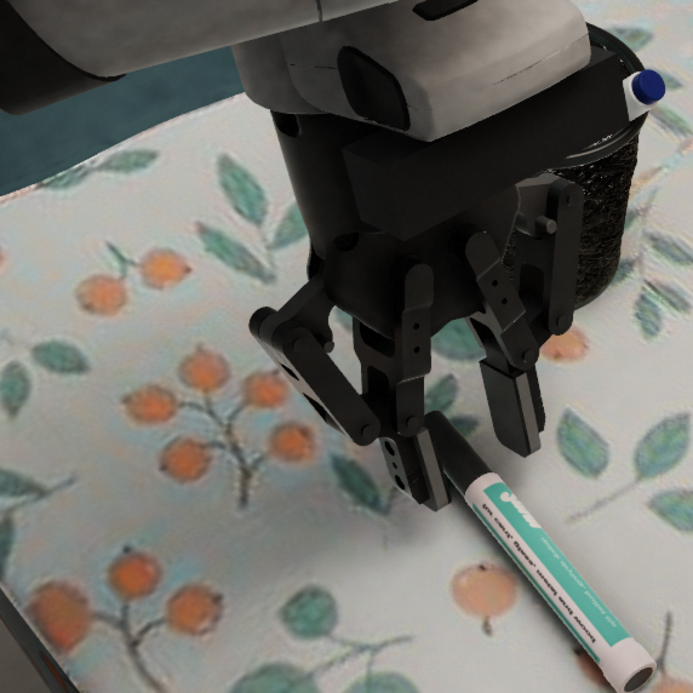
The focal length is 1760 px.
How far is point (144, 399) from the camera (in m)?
0.722
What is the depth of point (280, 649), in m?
0.650
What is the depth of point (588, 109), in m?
0.556
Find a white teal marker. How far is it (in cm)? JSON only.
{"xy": [509, 516], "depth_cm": 67.2}
